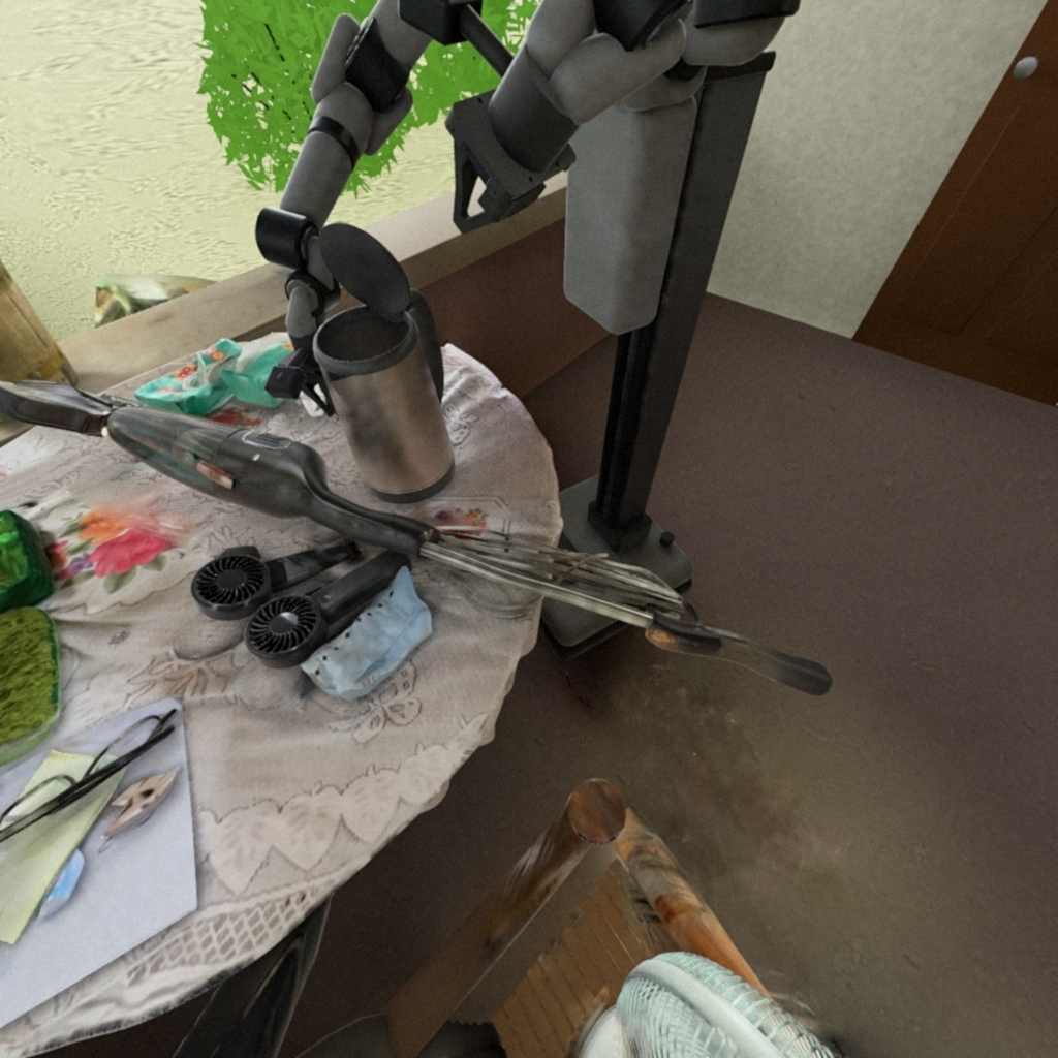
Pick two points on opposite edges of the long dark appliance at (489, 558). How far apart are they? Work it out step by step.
Physical size ≈ 80.9 cm
Endpoints: (214, 458), (832, 683)
Size in pixels = √((832 - 214)² + (683 - 458)²) = 658 px
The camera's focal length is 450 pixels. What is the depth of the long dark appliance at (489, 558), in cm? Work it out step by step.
Depth = focal length · physical size / size in pixels = 450 · 80.9 / 658 = 55.3 cm
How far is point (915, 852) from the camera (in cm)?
105.3
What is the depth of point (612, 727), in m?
1.237
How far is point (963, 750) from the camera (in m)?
1.178
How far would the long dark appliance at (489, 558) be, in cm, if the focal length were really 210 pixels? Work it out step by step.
Depth = focal length · physical size / size in pixels = 210 · 80.9 / 658 = 25.8 cm
